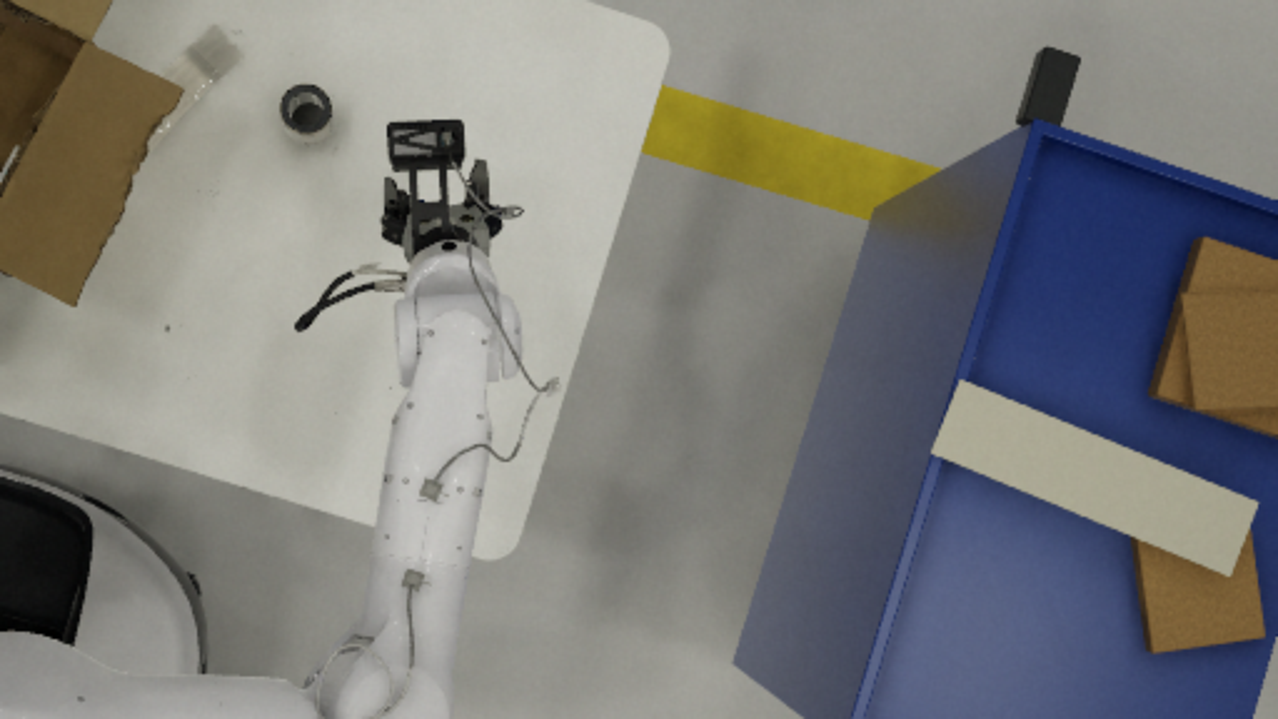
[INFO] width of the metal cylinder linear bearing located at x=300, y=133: 0.2 ft
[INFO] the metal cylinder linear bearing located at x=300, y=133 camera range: 6.4 ft
